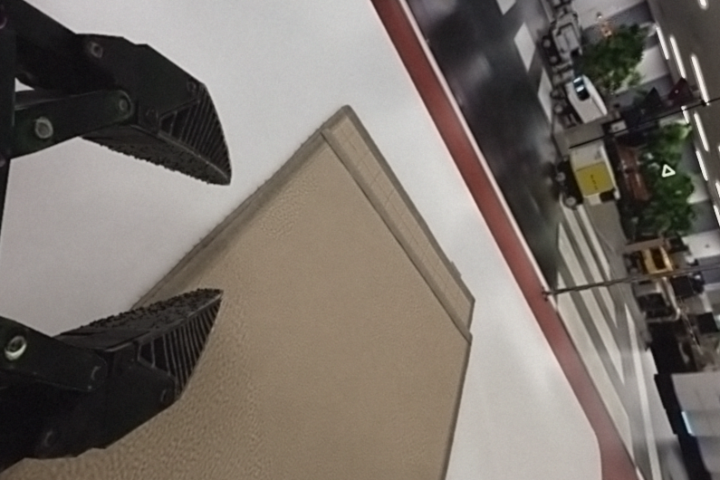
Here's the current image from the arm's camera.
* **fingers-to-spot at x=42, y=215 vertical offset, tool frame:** 1.1 cm up
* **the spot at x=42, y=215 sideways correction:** 10.2 cm to the left
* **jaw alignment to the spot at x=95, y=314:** 7.9 cm to the left, then 4.2 cm down
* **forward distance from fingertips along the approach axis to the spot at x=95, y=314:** 2.9 cm
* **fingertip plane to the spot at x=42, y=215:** 1.5 cm
